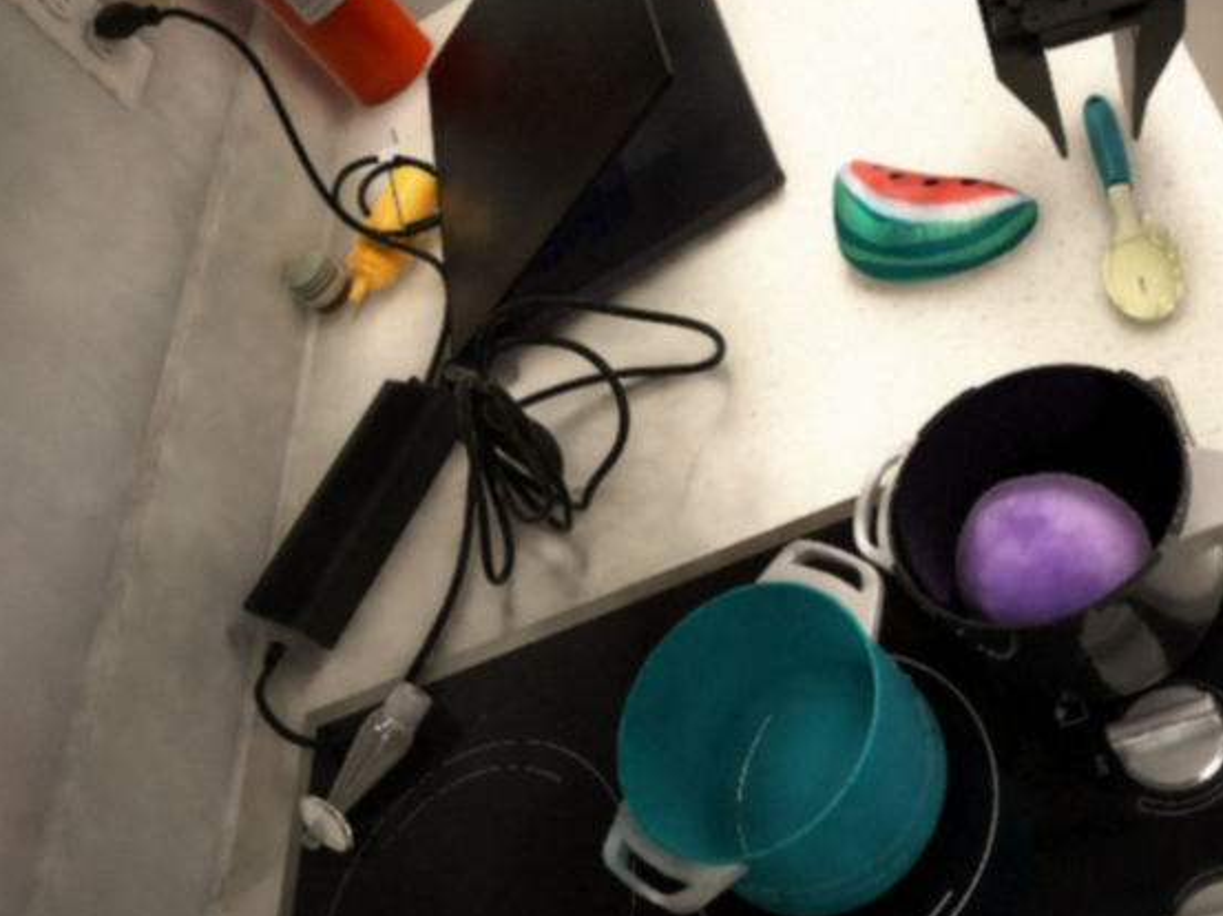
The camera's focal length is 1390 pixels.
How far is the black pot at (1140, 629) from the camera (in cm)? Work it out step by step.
Real span ≈ 11.5 cm
Edges: (1042, 365), (1214, 619)
Apparent span = √((1214 - 1042)² + (619 - 365)²) = 307 px
Depth = focal length × real span / apparent span = 1390 × 11.5 / 307 = 52.1 cm
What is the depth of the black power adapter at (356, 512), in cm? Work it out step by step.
Real span ≈ 16.9 cm
Edges: (285, 632), (431, 387)
Apparent span = √((431 - 285)² + (632 - 387)²) = 285 px
Depth = focal length × real span / apparent span = 1390 × 16.9 / 285 = 82.4 cm
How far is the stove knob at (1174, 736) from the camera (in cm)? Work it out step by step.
Real span ≈ 4.2 cm
Edges: (1133, 778), (1212, 699)
Apparent span = √((1212 - 1133)² + (778 - 699)²) = 112 px
Depth = focal length × real span / apparent span = 1390 × 4.2 / 112 = 52.1 cm
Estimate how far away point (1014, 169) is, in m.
0.74
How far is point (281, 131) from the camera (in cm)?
109.8
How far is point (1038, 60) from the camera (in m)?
0.59
